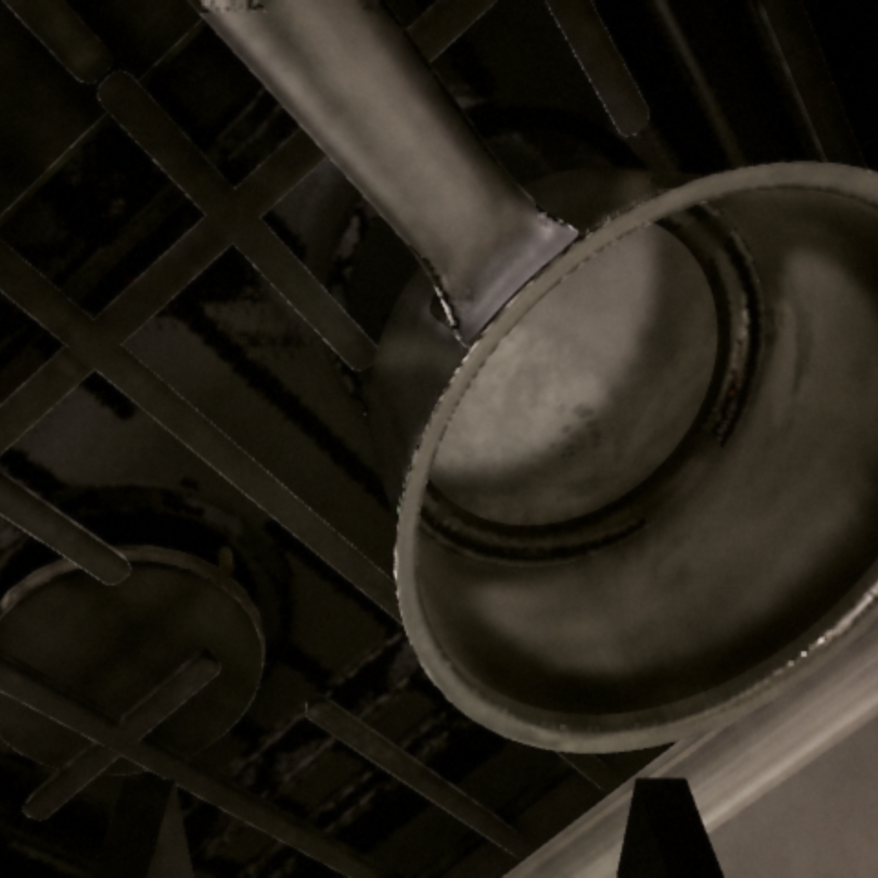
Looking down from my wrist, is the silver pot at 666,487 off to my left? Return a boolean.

False

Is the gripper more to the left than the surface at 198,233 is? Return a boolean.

False

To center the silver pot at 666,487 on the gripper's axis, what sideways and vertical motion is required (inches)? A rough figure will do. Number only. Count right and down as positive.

[4, 2]

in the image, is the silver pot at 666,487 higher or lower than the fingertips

Higher

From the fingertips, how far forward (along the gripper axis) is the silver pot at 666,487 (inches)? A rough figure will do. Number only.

6

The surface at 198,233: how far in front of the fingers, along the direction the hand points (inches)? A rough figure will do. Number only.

5

